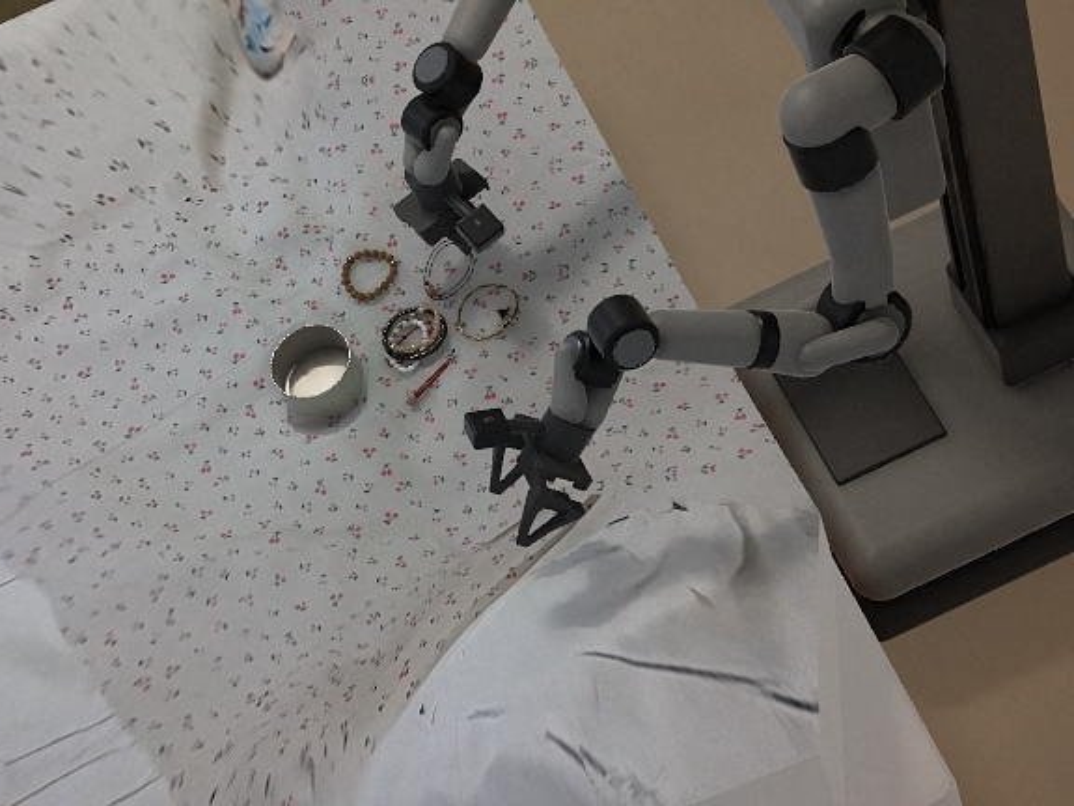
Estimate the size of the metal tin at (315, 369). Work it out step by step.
True span ≈ 11.2 cm
Endpoints: (291, 332), (341, 410)
Span in pixels = √((341 - 291)² + (410 - 332)²) = 93 px
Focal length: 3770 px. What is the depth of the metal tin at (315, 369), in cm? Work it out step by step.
Distance = focal length × true span / span in pixels = 3770 × 11.2 / 93 = 454.0 cm
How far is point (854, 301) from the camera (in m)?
4.030
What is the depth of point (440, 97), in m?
4.318
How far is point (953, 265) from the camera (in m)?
4.593
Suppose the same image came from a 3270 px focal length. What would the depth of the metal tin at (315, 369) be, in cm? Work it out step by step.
Distance = focal length × true span / span in pixels = 3270 × 11.2 / 93 = 393.8 cm
